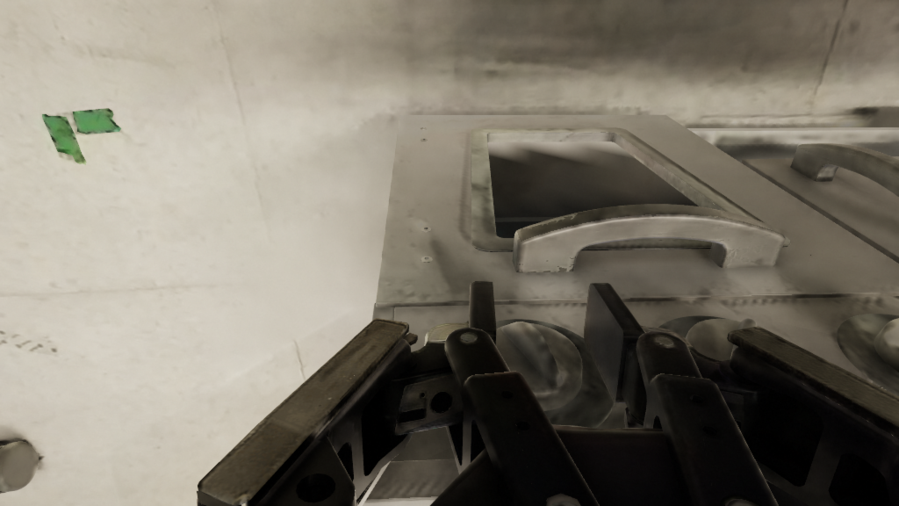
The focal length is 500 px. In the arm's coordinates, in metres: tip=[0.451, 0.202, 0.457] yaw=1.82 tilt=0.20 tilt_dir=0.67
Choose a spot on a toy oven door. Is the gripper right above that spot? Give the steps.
Toy oven door: pixel (528, 177)
Where the gripper would land: (459, 75)
Gap right in the picture ~ 0.036 m
Gap up in the picture ~ -0.030 m
Picture right, in the arm's axes = (cos(yaw), sin(yaw)) = (cos(1.82), sin(1.82)) = (-0.247, 0.969)
Picture up, in the arm's axes = (-sin(yaw), cos(yaw)) = (-0.969, -0.247)
Move = gap right * picture right + gap up * picture up = 0.036 * (-0.247, 0.969) + (-0.030) * (-0.969, -0.247) = (0.020, 0.042) m
Goal = tip + move = (0.451, 0.202) + (0.020, 0.042) = (0.471, 0.244) m
Distance to move = sqrt(0.020**2 + 0.042**2) = 0.047 m
Lined up (within 0.02 m)? 0.047 >= 0.02, so no
